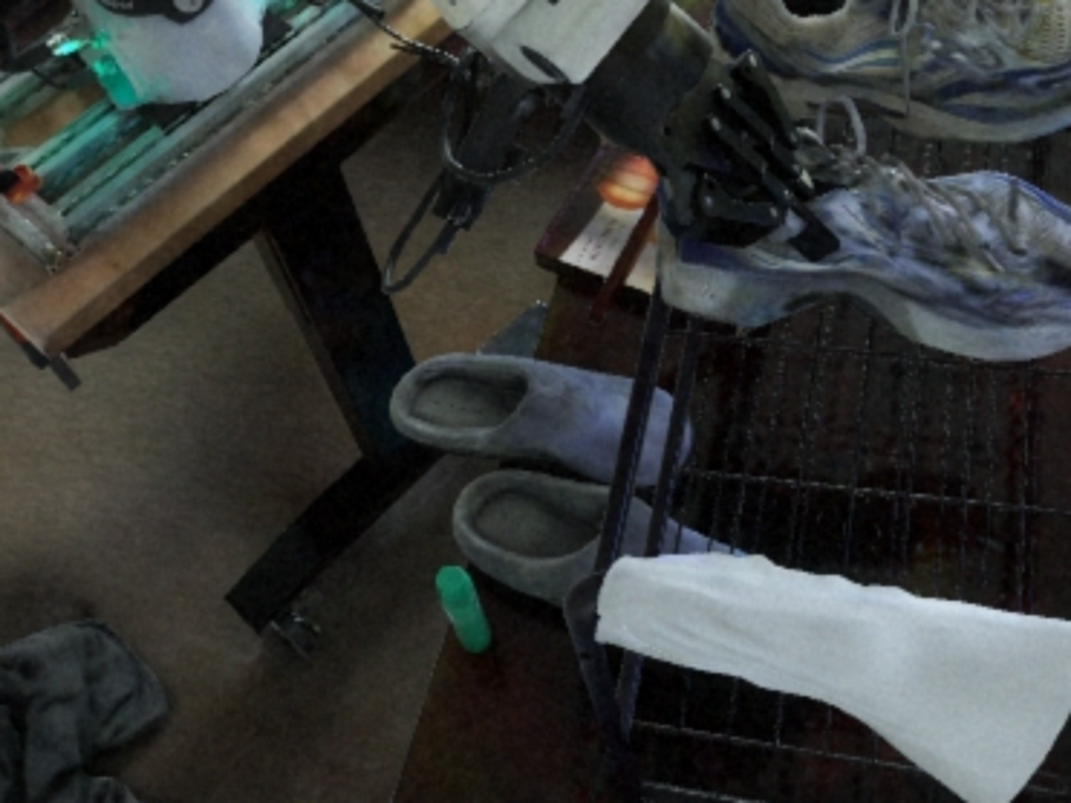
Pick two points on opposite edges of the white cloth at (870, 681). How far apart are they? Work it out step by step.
True size: about 21.6 cm
Edges: (598, 625), (1064, 722)
Size in pixels = sqrt((1064 - 598)^2 + (722 - 625)^2) = 476 px
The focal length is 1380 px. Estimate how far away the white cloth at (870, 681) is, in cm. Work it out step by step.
Distance from the camera = focal length * true size / size in pixels = 1380 * 21.6 / 476 = 62.6 cm
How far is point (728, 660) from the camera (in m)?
0.64
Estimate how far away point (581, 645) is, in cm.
71.3
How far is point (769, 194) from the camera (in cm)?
71.6
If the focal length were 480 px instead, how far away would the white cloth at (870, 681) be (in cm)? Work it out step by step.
Distance from the camera = focal length * true size / size in pixels = 480 * 21.6 / 476 = 21.8 cm
